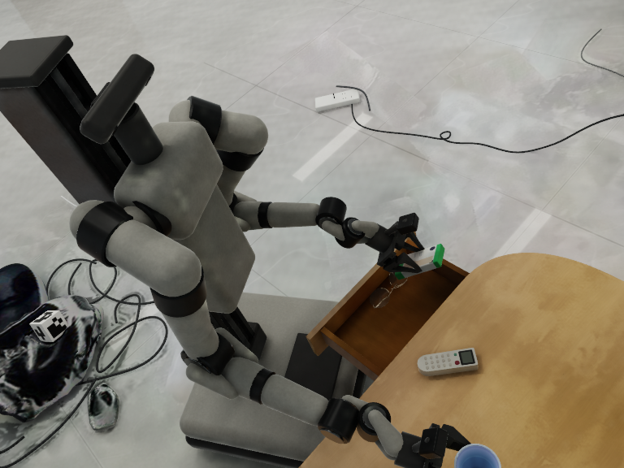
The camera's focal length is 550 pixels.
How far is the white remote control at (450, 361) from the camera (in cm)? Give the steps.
Physical span ≈ 12.3 cm
Edges: (417, 366), (476, 358)
Span in the image = √((476 - 417)² + (366 - 358)²) = 60 px
Depth = focal length × physical span / span in the image = 550 × 12.3 / 60 = 112.8 cm
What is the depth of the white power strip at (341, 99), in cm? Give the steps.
Physical span ≈ 20.9 cm
Edges: (315, 105), (359, 95)
Span in the image = √((359 - 315)² + (105 - 95)²) = 45 px
Depth = focal length × physical span / span in the image = 550 × 20.9 / 45 = 255.4 cm
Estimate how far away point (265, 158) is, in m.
2.460
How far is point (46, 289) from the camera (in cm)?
226.3
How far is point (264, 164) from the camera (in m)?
2.433
